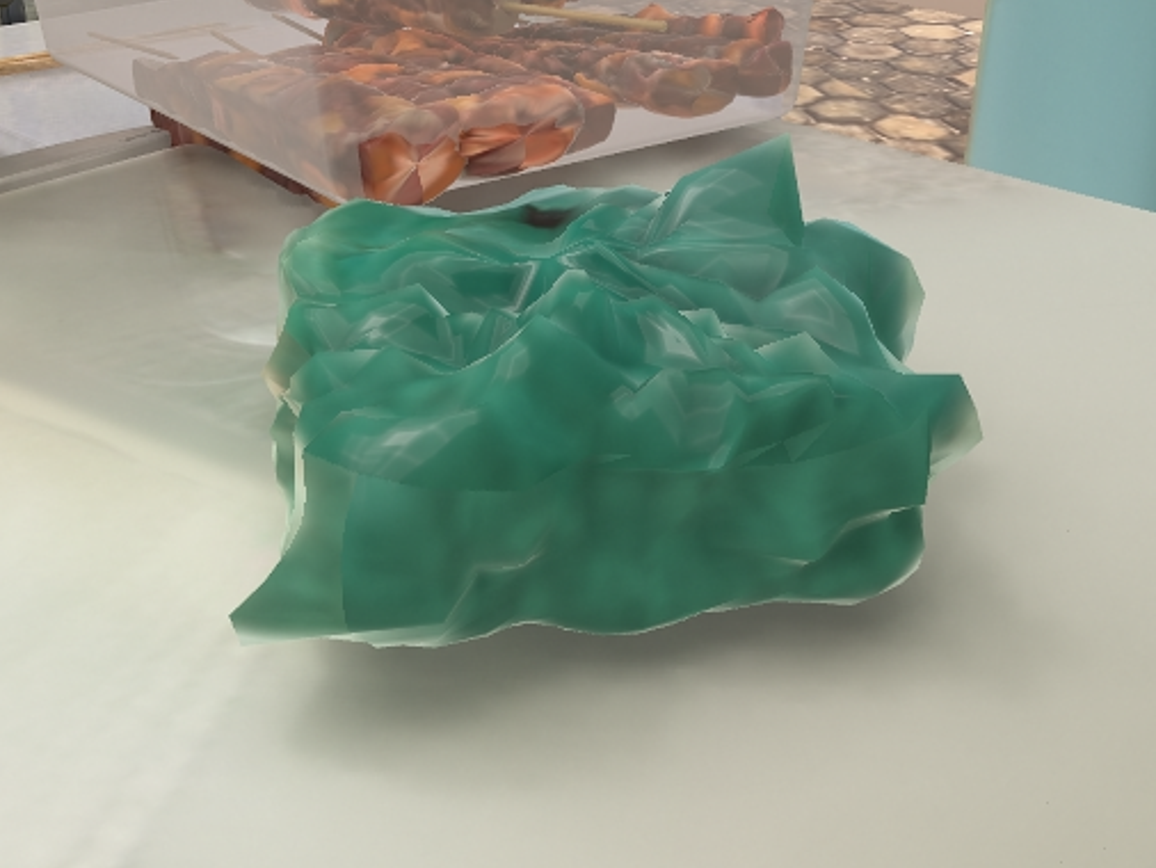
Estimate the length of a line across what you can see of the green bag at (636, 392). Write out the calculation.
True size ≈ 18.5 cm
Opposite edges: (274, 441), (906, 357)
Size in the image = √((906 - 274)² + (441 - 357)²) = 638 px
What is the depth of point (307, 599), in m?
0.396
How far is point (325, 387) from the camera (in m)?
0.439
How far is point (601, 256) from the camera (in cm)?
48.0
